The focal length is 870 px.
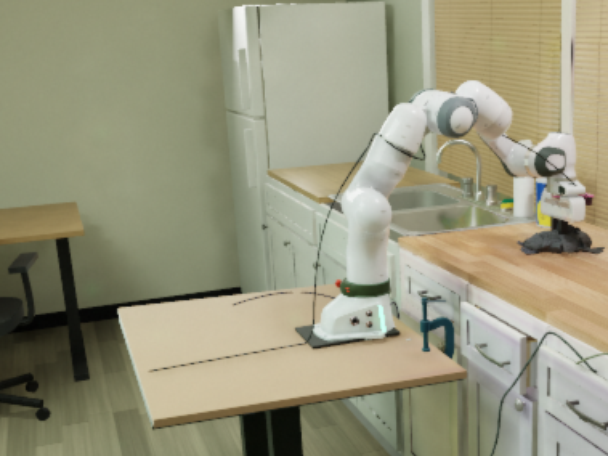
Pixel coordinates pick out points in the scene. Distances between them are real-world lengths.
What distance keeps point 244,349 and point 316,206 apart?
1486 mm

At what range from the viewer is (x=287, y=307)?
2616 millimetres

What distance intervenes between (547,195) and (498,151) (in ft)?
0.75

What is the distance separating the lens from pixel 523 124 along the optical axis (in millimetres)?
3293

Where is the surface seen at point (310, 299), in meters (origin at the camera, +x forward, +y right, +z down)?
(2.691, 0.021, 0.222)

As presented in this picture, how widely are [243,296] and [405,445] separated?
782 mm

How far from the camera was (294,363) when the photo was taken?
215.0 centimetres

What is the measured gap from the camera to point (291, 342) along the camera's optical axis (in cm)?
230.3

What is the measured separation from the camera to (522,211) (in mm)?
3022

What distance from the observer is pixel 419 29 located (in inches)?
168.20

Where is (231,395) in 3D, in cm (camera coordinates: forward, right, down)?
(196.7, -16.2, 38.0)

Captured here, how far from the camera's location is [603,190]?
283.7cm

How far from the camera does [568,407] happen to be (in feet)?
6.01

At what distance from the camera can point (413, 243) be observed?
276.5 cm

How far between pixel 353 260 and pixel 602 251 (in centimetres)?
78.6

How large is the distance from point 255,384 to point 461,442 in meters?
0.80

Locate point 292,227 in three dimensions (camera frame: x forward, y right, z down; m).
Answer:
(4.028, -0.048, -0.001)
